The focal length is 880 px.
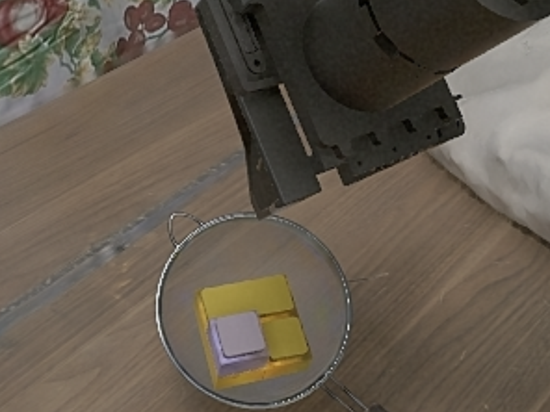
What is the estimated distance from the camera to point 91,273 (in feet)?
2.336

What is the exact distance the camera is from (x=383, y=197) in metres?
0.767

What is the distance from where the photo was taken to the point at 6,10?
2.914 feet

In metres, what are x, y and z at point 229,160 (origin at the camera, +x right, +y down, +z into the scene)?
(-0.043, -0.044, 0.835)

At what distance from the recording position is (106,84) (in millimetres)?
985

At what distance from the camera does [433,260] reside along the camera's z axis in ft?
2.272

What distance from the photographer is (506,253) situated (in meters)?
0.693

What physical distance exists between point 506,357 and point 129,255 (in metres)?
0.312

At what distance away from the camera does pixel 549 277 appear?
0.666 metres

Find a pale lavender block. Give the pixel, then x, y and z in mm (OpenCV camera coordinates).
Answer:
(244, 331), at (-19, 78, 550)

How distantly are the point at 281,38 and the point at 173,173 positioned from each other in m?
0.468

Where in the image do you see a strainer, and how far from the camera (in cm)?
(194, 264), 60.3 cm

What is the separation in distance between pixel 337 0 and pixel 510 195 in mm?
401

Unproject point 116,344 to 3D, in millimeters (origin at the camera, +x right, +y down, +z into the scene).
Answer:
(-115, 100, 644)

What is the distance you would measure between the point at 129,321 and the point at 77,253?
0.339 ft

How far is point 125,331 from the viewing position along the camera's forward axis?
2.147ft
